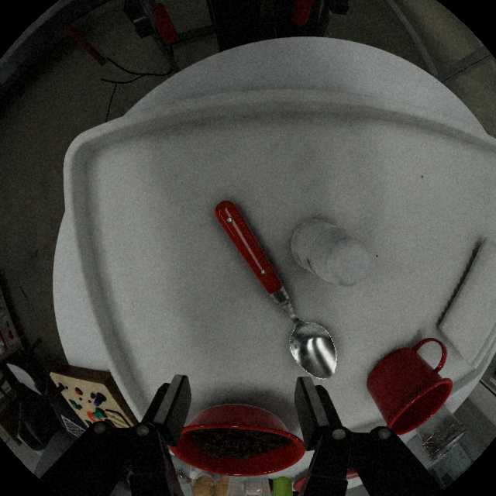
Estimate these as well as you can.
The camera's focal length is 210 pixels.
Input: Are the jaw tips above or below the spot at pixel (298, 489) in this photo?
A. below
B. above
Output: B. above
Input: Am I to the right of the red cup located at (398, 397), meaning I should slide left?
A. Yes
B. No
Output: B. No
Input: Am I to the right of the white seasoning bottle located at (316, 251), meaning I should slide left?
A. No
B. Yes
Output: A. No
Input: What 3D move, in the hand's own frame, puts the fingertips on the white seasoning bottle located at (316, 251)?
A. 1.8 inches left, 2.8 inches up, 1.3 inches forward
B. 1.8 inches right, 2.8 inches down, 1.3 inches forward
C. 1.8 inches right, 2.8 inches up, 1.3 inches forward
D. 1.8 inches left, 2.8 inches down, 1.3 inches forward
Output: C. 1.8 inches right, 2.8 inches up, 1.3 inches forward
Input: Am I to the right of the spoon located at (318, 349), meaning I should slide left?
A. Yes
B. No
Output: B. No
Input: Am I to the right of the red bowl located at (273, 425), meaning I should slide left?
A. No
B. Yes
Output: A. No
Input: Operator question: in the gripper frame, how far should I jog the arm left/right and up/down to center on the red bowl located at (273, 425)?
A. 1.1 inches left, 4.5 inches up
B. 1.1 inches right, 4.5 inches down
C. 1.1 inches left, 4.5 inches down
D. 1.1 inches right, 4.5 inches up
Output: B. 1.1 inches right, 4.5 inches down
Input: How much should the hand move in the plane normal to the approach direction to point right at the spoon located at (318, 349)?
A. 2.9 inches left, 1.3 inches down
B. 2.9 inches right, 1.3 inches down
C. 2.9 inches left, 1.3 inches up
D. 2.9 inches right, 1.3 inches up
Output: B. 2.9 inches right, 1.3 inches down
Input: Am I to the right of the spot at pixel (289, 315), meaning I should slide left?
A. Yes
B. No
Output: B. No
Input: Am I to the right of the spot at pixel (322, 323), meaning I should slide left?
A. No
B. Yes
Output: A. No
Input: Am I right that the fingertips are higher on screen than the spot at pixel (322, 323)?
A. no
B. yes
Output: A. no
